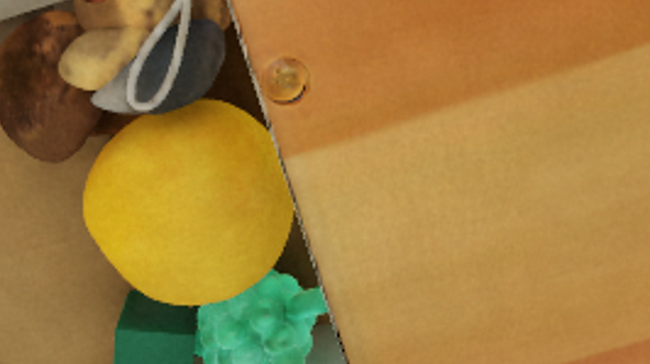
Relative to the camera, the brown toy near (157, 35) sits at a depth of 14 centimetres.
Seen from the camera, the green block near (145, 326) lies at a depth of 19 centimetres.
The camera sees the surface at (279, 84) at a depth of 10 centimetres.
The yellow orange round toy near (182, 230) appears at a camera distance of 14 centimetres.
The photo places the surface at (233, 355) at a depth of 18 centimetres.
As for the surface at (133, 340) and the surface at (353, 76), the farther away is the surface at (133, 340).
